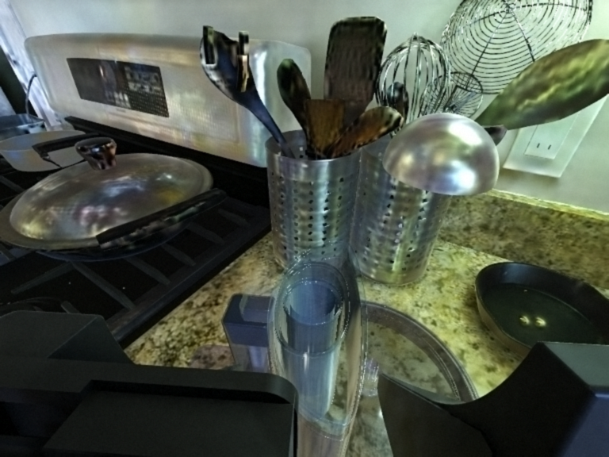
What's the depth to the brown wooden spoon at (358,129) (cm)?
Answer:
28.3cm
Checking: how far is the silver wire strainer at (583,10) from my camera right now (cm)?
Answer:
25.7cm
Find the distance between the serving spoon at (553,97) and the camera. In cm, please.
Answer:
23.4cm
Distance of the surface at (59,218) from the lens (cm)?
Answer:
31.7cm
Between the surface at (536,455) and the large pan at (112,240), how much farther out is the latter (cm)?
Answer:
20.8cm
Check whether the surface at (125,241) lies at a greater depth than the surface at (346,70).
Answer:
no
